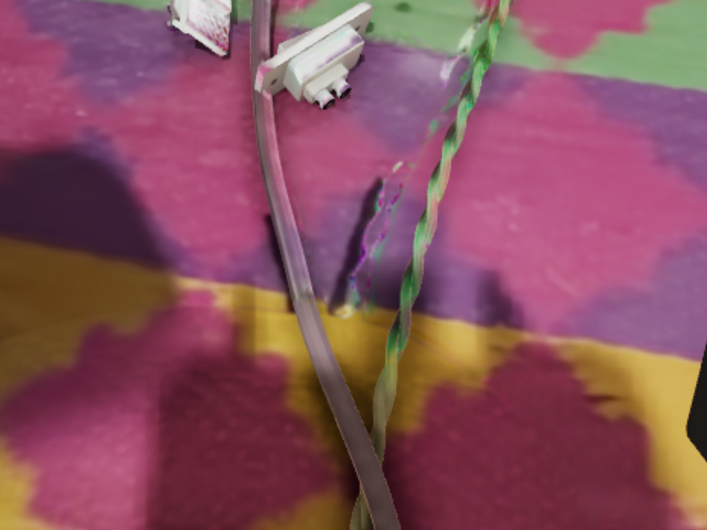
Prompt: How much is the distance from the cable located at column 349, row 425 to the white switch located at column 307, row 66, in cm? Tell me briefly.
Response: ~13.4 centimeters

Prompt: How much is the distance from the point at column 372, row 475 to the point at column 384, row 386, in cm? Tell me briefly.
Response: ~3.1 centimeters

Prompt: How much is the distance from the point at column 450, row 168 to the point at column 186, row 14, in cm? Tell me briefly.
Response: ~11.7 centimeters

Prompt: How much is the distance from the point at column 265, row 15 to the point at column 428, row 226, in cm? Tell me briefly.
Response: ~10.9 centimeters

